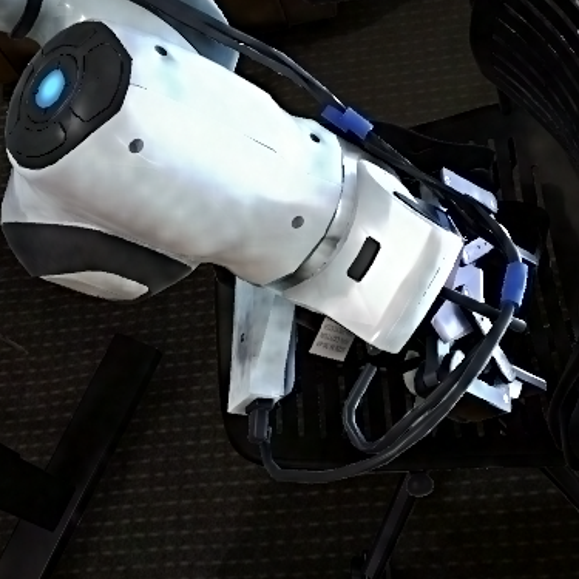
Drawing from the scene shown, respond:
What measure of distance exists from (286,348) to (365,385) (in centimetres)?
5.6

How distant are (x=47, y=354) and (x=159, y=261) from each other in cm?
137.9

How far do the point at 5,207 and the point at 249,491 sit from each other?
1145mm

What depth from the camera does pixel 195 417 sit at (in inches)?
64.67

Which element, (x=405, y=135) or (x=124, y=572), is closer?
(x=405, y=135)

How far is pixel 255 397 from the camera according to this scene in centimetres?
51.9

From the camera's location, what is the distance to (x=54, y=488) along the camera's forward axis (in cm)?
148.7

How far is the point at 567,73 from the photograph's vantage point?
0.923 metres

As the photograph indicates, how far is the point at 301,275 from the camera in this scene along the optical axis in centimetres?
45.3

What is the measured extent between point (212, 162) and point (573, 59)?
0.614 meters

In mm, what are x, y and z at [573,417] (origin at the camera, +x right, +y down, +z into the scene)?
(242, 110, 782)

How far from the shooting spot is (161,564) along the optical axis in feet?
5.073

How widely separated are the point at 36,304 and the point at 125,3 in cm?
140.9

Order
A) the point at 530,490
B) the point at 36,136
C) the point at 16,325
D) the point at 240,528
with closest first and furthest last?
the point at 36,136 → the point at 530,490 → the point at 240,528 → the point at 16,325

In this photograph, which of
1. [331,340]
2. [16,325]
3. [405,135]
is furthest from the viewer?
[16,325]

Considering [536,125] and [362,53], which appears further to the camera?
[362,53]

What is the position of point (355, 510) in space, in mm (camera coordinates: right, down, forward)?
(107, 355, 1502)

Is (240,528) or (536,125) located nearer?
(536,125)

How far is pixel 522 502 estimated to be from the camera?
4.722 feet

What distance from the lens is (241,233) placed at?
0.425 m

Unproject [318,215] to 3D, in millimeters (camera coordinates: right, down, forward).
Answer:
(14, -35, 436)

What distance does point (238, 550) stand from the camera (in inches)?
59.97

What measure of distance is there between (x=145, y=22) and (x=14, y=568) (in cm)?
122.6
